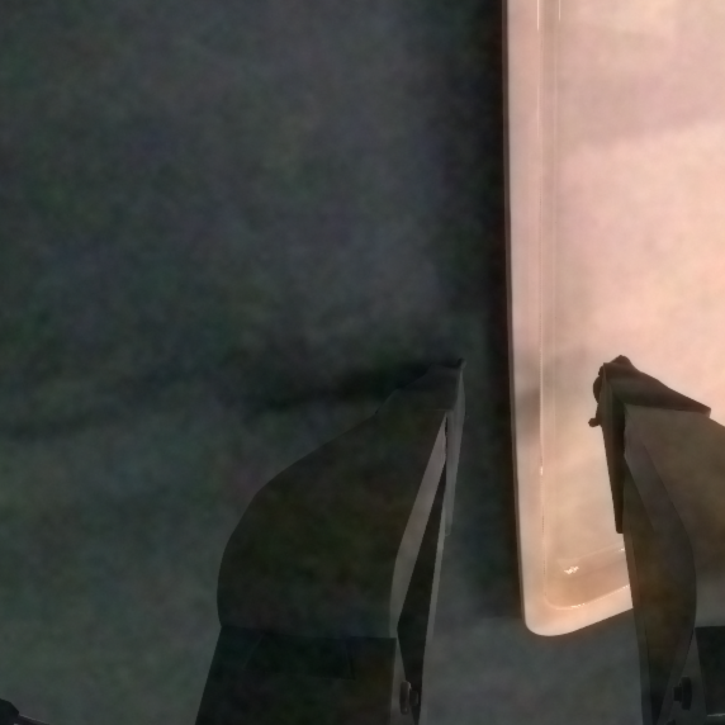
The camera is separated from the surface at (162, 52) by 10.8 cm.
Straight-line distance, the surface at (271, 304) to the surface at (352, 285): 1.5 cm.
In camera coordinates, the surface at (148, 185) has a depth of 12.0 cm.
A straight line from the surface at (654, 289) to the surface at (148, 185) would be 10.6 cm long.
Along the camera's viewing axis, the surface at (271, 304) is 13.8 cm out.
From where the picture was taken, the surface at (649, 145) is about 13.5 cm away.
